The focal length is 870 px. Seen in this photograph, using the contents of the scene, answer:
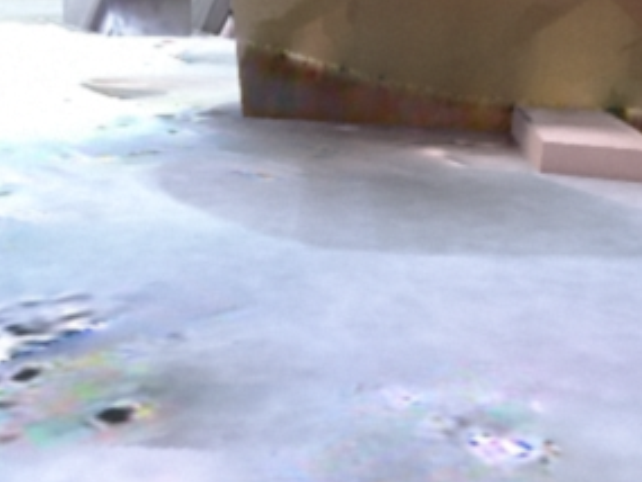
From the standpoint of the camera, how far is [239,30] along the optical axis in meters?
0.98

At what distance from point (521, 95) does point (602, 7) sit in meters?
0.12

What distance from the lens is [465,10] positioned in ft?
3.10

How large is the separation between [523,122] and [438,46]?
0.443ft

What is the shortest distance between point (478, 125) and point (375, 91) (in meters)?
0.12

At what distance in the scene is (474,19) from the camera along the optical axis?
94.8 cm

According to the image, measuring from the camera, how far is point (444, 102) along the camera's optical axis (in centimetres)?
98.7

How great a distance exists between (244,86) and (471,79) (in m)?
0.26

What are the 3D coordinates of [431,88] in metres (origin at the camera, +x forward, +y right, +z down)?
(0.984, 0.125, -0.172)

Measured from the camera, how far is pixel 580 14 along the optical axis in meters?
0.93

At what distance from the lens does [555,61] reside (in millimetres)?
951

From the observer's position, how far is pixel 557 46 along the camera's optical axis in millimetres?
944

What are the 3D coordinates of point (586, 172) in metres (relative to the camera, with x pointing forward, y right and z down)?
(0.798, 0.244, -0.063)

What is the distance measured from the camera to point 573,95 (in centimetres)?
96.1
